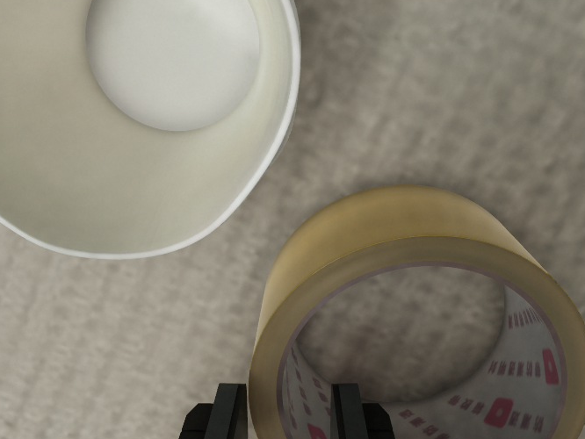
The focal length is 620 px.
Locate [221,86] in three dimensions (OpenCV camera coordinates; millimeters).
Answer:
(-21, -39, 182)

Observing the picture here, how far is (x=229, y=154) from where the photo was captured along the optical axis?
144mm

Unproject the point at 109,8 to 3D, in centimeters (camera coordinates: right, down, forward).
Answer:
(-5.2, -6.0, 17.6)

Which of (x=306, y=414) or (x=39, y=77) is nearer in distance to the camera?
(x=39, y=77)

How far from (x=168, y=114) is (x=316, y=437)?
0.352 feet

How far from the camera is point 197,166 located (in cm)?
15.2

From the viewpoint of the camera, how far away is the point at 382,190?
0.197m

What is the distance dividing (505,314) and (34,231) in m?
0.159

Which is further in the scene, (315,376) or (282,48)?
(315,376)

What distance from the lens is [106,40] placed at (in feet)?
0.587

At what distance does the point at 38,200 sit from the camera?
0.411 ft

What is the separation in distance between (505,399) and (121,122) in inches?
5.77

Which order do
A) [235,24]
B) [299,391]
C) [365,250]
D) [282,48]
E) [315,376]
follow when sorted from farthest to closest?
[315,376] > [299,391] > [235,24] > [365,250] > [282,48]

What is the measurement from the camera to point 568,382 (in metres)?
0.164

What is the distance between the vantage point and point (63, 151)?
147mm

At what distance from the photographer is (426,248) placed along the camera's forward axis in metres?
0.153

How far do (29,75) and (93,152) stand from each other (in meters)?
0.023

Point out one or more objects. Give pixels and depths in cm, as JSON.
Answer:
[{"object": "yellow tape roll", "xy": [475, 419], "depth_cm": 20.2}]
